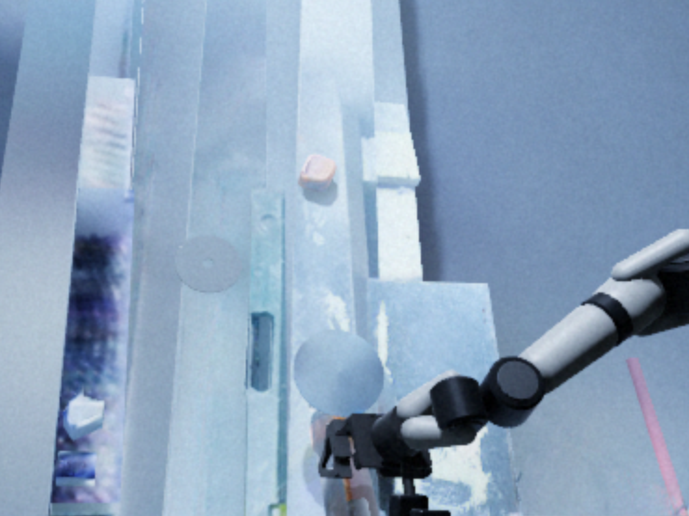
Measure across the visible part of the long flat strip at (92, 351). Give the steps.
Physical size ≈ 5.4 cm
Edges: (63, 350), (126, 353)
Size in the image = sqrt((126 - 63)^2 + (353 - 350)^2) = 63 px
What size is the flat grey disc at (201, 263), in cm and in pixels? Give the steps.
Physical size ≈ 9.5 cm
Edges: (175, 263), (241, 263)
Size in the image = 241 - 175 = 66 px
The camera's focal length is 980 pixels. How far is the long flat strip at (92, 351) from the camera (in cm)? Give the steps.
Distance = focal length * physical size / size in the image = 980 * 5.4 / 63 = 84.0 cm
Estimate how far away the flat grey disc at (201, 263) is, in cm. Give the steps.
Distance = focal length * physical size / size in the image = 980 * 9.5 / 66 = 141.1 cm
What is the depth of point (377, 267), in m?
1.460
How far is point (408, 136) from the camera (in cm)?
164.5
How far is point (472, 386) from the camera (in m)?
1.089
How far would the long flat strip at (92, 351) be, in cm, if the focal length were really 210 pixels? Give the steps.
Distance = focal length * physical size / size in the image = 210 * 5.4 / 63 = 18.0 cm
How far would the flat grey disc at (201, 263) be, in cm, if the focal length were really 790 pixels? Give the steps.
Distance = focal length * physical size / size in the image = 790 * 9.5 / 66 = 113.7 cm
